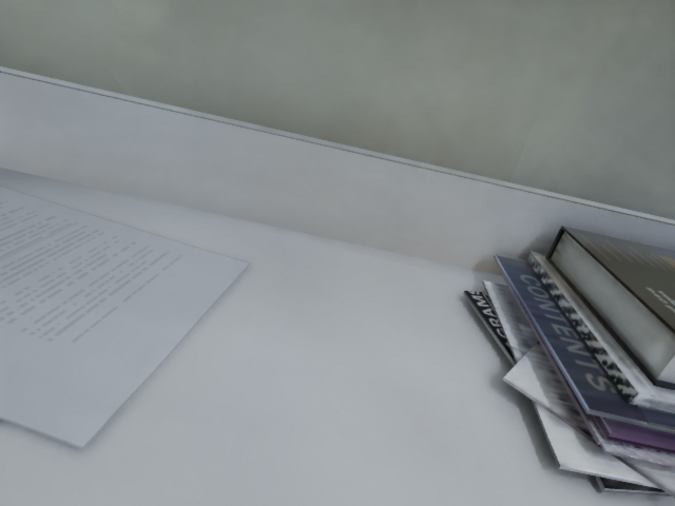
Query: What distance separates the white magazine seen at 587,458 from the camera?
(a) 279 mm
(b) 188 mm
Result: a
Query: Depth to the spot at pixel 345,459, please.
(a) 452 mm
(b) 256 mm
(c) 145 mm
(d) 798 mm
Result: b
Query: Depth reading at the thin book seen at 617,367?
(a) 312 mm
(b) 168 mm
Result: a
